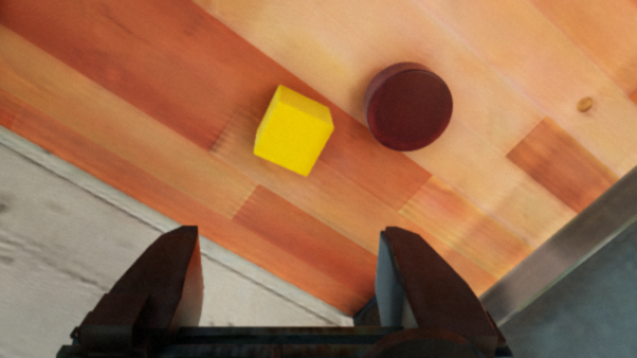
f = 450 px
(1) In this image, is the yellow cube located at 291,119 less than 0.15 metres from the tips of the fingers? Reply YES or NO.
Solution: YES
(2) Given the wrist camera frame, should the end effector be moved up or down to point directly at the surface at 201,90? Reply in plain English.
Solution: Up, in its own frame.
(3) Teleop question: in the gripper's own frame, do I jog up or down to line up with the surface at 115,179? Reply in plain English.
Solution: In the tool frame, pointing straight at the surface at 115,179 requires the gripper to move down.
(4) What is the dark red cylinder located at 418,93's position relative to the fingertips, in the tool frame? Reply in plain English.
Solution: Approximately 0.058 metres right, 0.038 metres up and 0.085 metres forward.
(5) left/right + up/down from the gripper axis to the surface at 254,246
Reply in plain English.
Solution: To center the surface at 254,246 on the tool axis, the gripper moves 0.024 metres left and 0.057 metres down.
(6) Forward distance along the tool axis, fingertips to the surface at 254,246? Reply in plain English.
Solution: Still 0.111 metres.
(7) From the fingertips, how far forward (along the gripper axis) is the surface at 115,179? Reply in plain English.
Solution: Close to 0.104 metres.
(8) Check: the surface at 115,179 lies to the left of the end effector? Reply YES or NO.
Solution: YES
